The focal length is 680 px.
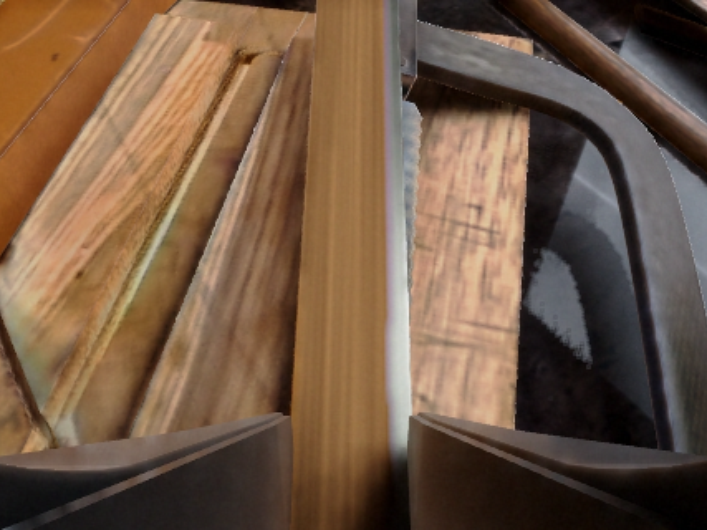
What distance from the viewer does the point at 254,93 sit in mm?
239

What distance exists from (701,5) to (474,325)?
8.06 inches

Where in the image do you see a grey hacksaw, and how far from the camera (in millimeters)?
[696, 370], 189 millimeters

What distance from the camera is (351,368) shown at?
0.341ft

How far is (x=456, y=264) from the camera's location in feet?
0.643

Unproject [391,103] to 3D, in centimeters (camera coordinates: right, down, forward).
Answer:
(0.7, -3.2, 13.2)

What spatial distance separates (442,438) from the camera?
64 millimetres

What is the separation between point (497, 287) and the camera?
19.1cm

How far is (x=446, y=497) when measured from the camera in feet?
0.206

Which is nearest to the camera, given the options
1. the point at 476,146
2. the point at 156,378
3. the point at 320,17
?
the point at 320,17

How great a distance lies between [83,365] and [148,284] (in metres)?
0.028

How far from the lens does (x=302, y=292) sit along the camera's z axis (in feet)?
0.364

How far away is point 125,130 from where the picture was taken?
0.719 ft

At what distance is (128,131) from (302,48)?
70 millimetres

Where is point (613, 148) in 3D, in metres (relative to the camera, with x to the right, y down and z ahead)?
(0.087, -0.039, 0.227)

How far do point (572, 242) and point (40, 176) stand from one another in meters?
0.196

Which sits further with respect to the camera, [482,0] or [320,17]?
[482,0]

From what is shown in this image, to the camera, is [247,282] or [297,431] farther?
[247,282]
